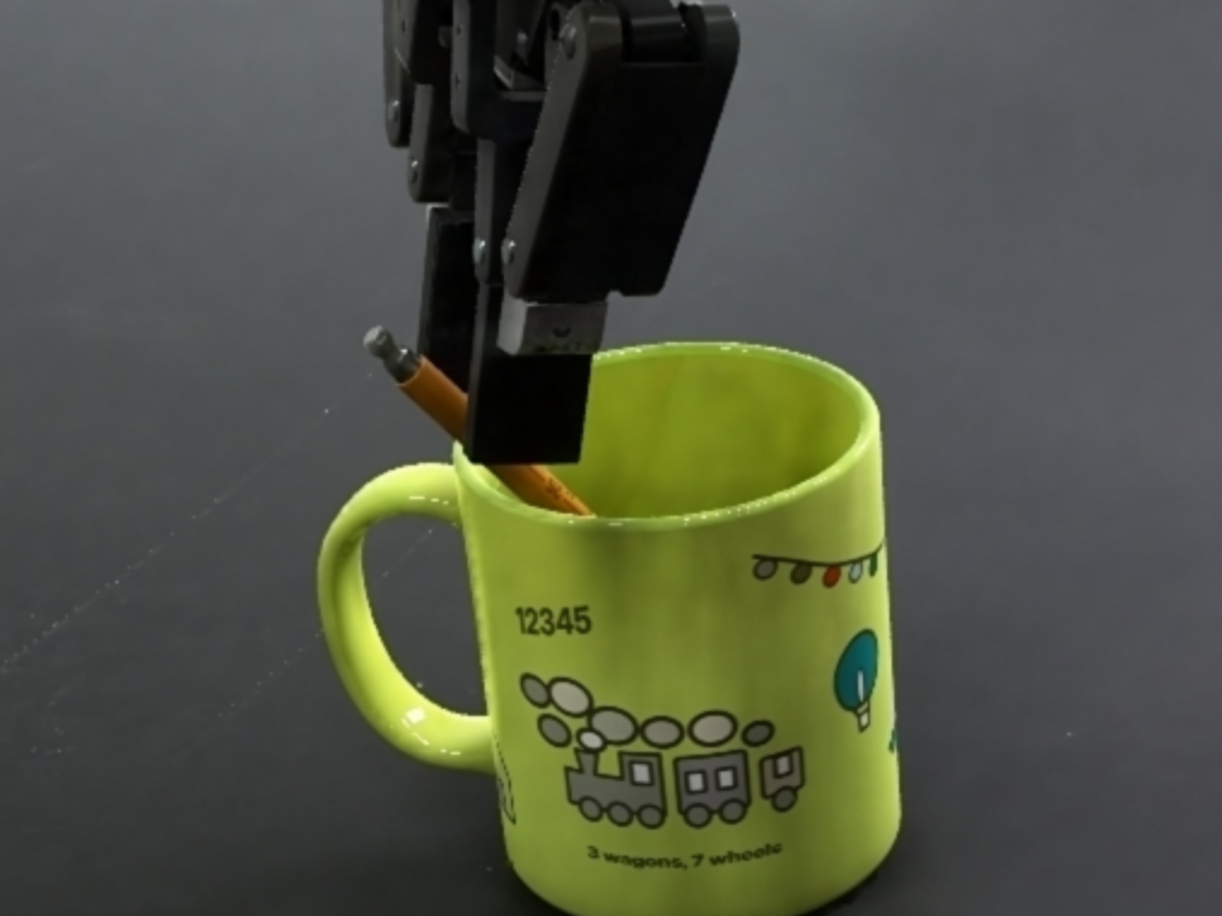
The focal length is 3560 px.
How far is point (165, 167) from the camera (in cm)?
117.0
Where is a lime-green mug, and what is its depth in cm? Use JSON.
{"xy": [712, 596], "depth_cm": 68.7}
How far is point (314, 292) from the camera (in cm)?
105.7
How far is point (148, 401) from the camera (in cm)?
100.2
